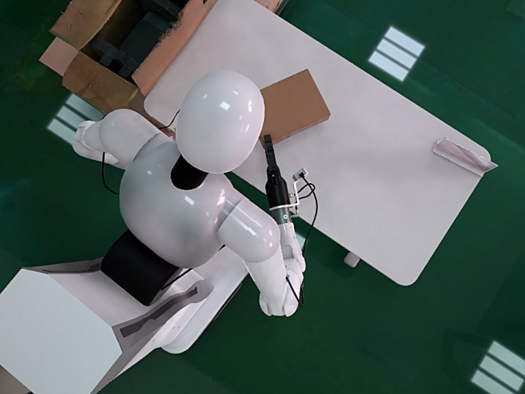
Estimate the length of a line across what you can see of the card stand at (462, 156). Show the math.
True size ~ 20.8 cm
Edges: (436, 143), (488, 170)
Size in pixels = sqrt((488 - 436)**2 + (170 - 143)**2) = 59 px
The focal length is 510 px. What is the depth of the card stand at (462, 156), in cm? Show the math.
Depth = focal length * true size / size in pixels = 510 * 20.8 / 59 = 179.8 cm
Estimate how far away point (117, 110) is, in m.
1.244
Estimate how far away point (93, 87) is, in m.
1.855
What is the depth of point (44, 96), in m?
2.634
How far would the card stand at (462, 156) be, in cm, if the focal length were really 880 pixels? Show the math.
Depth = focal length * true size / size in pixels = 880 * 20.8 / 59 = 310.2 cm
